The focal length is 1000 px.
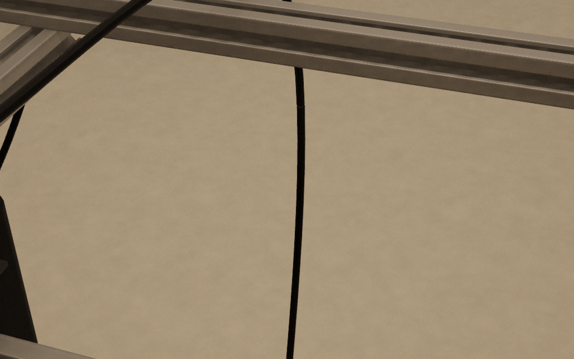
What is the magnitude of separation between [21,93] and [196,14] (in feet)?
0.417

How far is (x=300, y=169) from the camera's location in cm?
52.1

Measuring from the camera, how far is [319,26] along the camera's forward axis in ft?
1.309

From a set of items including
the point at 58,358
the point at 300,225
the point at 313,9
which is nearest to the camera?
the point at 58,358

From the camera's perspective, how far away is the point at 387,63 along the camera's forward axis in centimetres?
40.2

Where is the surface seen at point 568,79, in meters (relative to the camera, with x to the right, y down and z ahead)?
(0.107, -0.038, 0.380)

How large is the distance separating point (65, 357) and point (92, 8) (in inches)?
8.56

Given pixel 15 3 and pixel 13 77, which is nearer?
pixel 13 77

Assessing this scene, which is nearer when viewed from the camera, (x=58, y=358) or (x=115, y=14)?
(x=58, y=358)

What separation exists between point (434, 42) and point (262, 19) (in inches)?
2.79

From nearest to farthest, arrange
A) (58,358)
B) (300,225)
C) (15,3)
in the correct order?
1. (58,358)
2. (15,3)
3. (300,225)

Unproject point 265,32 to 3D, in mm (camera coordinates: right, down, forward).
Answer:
(-9, -60, 408)

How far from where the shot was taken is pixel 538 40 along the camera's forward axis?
38.4cm

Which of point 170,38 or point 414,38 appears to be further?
point 170,38

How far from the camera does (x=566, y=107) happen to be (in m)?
0.380

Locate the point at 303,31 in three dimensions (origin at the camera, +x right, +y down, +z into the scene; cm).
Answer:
(0.7, -6.0, 40.2)

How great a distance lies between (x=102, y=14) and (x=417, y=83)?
14.4 centimetres

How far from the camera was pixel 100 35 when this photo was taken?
0.332 meters

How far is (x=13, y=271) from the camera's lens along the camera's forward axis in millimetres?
523

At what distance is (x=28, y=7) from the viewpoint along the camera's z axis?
1.482 ft

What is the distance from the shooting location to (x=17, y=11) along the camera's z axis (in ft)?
1.472

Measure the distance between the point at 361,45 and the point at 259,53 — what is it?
46 mm

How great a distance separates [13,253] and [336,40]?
22.4 centimetres
